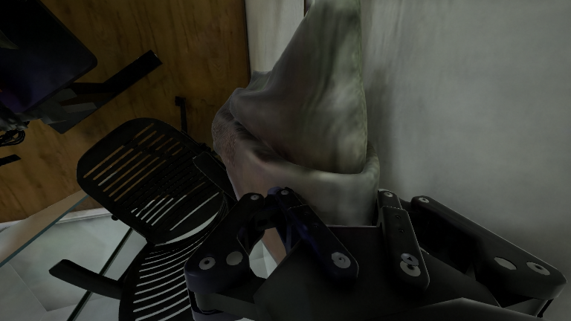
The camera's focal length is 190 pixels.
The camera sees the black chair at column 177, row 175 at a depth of 802 millimeters.
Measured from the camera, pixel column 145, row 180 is 771 millimeters away.
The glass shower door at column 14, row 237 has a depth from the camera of 766 millimeters.
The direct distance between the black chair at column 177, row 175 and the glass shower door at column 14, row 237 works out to 684 millimeters.
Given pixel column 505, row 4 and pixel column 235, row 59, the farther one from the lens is pixel column 235, row 59.
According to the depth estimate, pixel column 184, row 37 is 1005 millimeters from the camera.
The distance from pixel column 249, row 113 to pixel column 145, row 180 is 794 millimeters.
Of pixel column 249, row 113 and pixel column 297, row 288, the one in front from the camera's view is pixel column 297, row 288.
